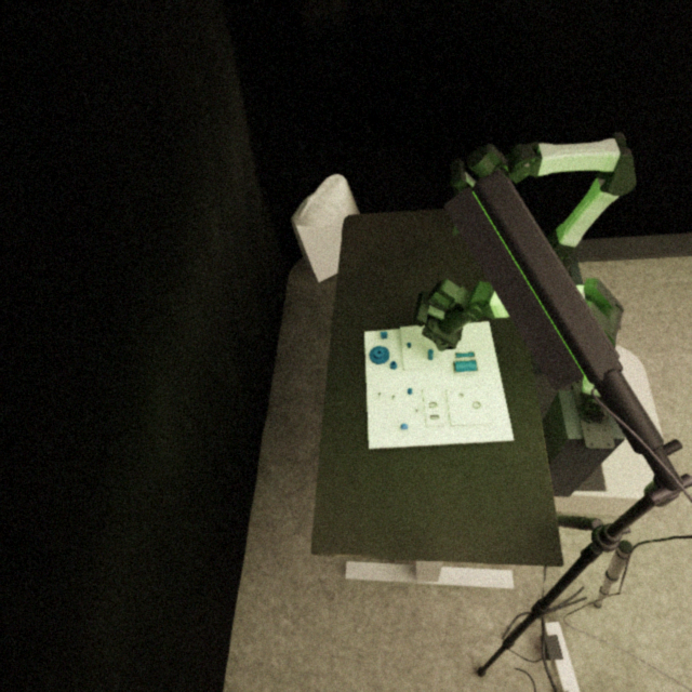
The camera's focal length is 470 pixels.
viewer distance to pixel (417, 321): 3.8 ft.
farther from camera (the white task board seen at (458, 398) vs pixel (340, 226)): Pixel (340, 226).
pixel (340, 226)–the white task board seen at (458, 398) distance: 5.0 ft.
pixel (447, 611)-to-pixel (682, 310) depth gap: 1.8 ft.
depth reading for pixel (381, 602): 6.1 ft.
